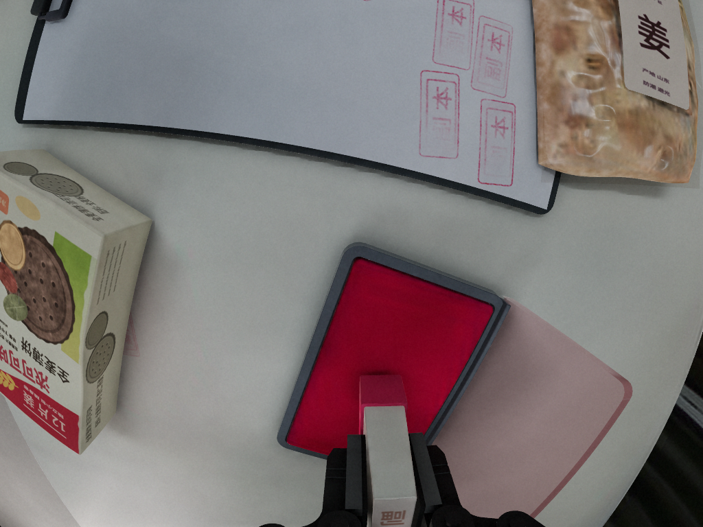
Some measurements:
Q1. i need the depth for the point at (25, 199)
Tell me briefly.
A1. The z-distance from the camera to the point at (25, 199) is 10.3 centimeters.

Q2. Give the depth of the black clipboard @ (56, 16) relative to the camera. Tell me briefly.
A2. The black clipboard @ (56, 16) lies at roughly 11.4 centimeters from the camera.

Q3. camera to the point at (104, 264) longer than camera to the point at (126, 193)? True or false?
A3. False.

